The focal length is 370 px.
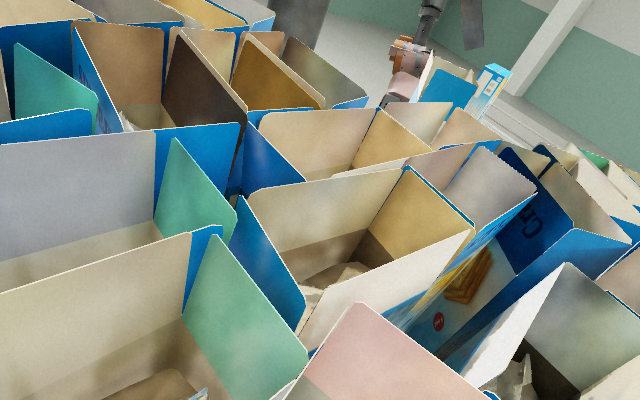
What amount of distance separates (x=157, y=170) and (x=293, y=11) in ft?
2.849

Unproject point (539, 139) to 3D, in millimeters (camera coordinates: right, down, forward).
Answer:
(1300, -358, 2173)

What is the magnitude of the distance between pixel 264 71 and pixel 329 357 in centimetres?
21.7

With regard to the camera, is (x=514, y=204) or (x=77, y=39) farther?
(x=514, y=204)

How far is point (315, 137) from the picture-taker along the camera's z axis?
10.02 inches

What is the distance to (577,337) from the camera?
0.207m

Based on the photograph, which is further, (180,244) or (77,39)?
(77,39)

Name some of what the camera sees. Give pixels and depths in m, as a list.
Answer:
- open cracker box (308, 71): 0.334 m

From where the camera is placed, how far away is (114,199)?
168mm

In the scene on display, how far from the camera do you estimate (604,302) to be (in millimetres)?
196

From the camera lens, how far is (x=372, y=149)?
293 mm

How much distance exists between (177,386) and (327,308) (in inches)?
2.82

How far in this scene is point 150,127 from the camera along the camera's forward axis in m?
0.288

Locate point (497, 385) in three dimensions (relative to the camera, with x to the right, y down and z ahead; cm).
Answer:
(10.1, 10.6, 20.9)

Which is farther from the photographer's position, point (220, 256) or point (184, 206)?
point (184, 206)

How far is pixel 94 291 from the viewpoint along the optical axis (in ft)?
0.364

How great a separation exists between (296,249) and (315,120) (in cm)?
8.7

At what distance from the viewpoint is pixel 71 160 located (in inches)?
5.63
